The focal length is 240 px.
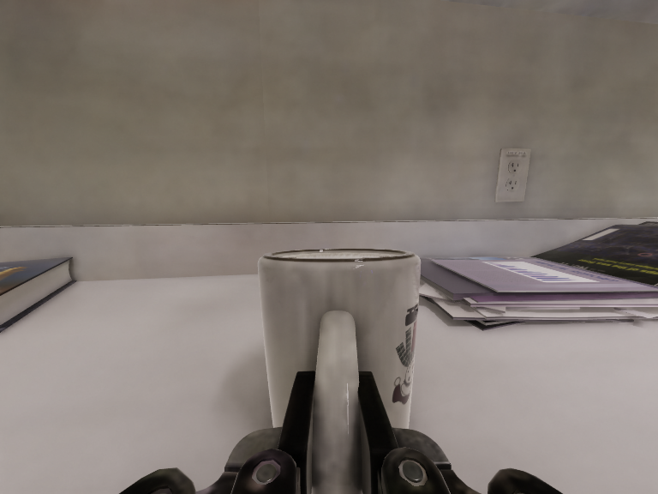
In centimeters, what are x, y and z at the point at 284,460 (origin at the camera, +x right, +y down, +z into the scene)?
(-0.9, 4.4, 4.9)

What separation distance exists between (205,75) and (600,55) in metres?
0.831

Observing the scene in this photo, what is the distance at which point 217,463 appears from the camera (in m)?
0.132

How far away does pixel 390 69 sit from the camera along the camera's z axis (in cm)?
47.1

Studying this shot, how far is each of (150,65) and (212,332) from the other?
18.86 inches

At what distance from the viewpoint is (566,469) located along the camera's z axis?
0.128 meters

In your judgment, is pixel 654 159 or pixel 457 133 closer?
pixel 457 133

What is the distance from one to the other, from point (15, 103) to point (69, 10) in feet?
0.589

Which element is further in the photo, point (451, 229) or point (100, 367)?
point (451, 229)

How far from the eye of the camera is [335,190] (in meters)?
0.499

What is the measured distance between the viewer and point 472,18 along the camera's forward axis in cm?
47.4

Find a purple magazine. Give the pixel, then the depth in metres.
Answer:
(507, 274), 0.368 metres

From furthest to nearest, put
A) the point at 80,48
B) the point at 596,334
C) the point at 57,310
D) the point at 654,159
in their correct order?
the point at 654,159, the point at 80,48, the point at 57,310, the point at 596,334

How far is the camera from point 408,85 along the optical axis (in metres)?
0.481

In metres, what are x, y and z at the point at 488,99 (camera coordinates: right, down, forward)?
(0.340, -0.313, 0.507)

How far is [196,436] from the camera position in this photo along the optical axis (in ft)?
0.481

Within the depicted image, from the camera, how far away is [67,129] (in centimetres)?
42.0

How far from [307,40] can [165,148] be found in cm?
33.2
